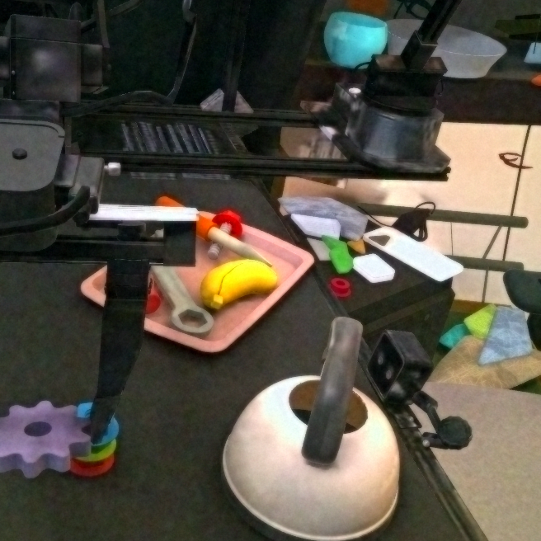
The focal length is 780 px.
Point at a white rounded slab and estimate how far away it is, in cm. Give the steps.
Location: (402, 246)
Edges: (371, 231), (454, 275)
Size in the image = sqrt((454 - 371)^2 + (275 - 231)^2) = 94 px
Physical size ≈ 15.0 cm
Depth = focal length * physical size / size in the image = 780 * 15.0 / 94 = 124.5 cm
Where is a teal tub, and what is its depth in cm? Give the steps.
Location: (352, 33)
Edges: (324, 35), (384, 45)
Size in the image = sqrt((384 - 324)^2 + (45 - 35)^2) = 61 px
Physical size ≈ 11.5 cm
Depth = focal length * physical size / size in the image = 780 * 11.5 / 61 = 147.0 cm
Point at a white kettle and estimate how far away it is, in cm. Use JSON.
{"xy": [321, 449], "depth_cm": 46.2}
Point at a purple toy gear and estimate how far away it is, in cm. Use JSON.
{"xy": [60, 439], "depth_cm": 37.3}
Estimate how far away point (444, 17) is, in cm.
93.7
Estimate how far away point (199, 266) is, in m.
0.77
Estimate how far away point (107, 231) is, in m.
0.81
